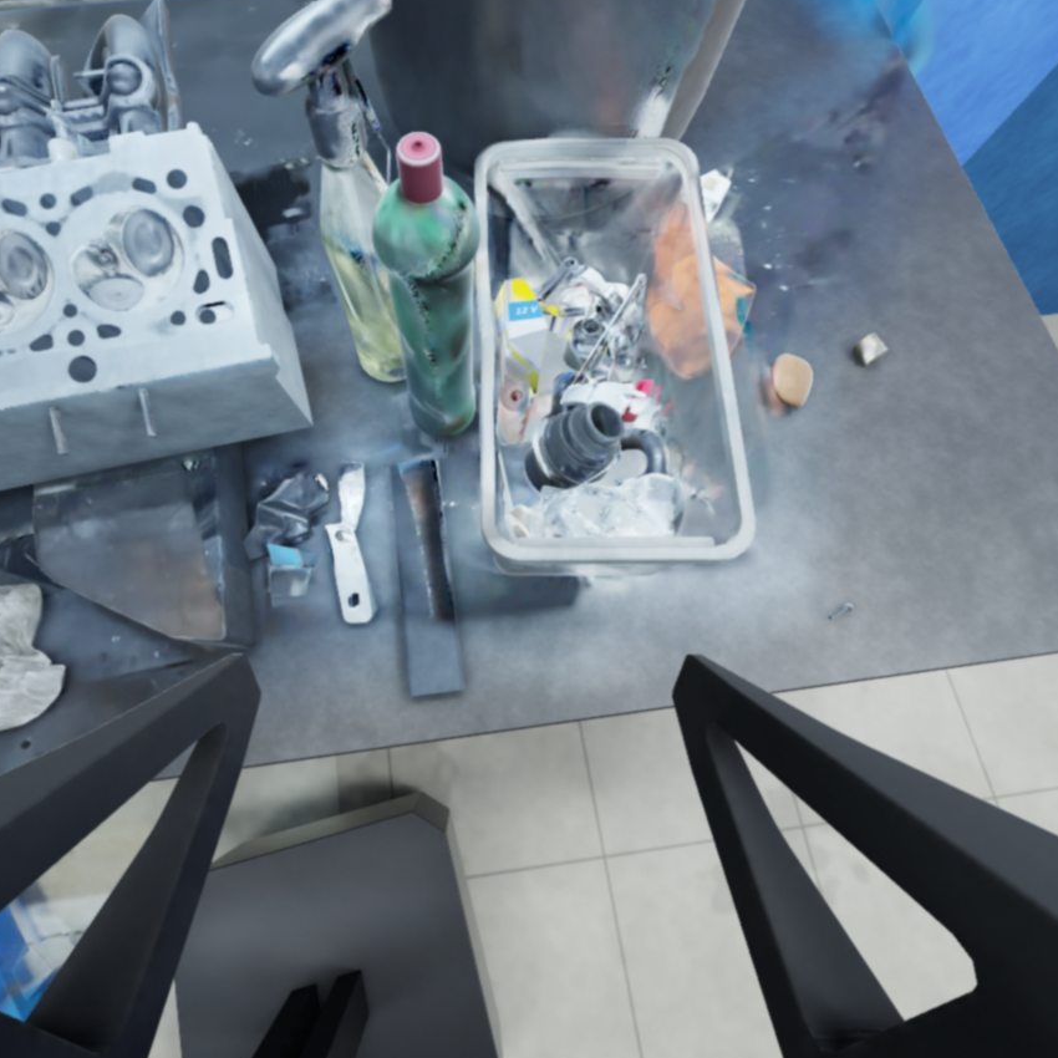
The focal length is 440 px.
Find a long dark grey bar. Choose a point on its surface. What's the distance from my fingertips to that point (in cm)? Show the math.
Where the fingertips would meet: at (466, 676), depth: about 10.2 cm
Long dark grey bar: at (430, 662), depth: about 39.4 cm
Ahead = object depth - fingertip depth = 39.4 - 10.2 = 29.2 cm
Right of the fingertips: about -3.5 cm
Down from the fingertips: about 4.7 cm
Distance = sqrt(ahead^2 + right^2 + down^2) = sqrt(29.2^2 + (-3.5)^2 + 4.7^2) = 29.8 cm
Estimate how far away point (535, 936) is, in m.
1.125
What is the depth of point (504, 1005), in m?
1.091
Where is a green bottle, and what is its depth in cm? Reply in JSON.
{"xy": [407, 242], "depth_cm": 26.9}
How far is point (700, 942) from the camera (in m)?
1.122
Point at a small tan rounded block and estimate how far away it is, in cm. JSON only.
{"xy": [789, 367], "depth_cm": 46.4}
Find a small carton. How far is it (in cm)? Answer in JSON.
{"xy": [517, 336], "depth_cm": 38.8}
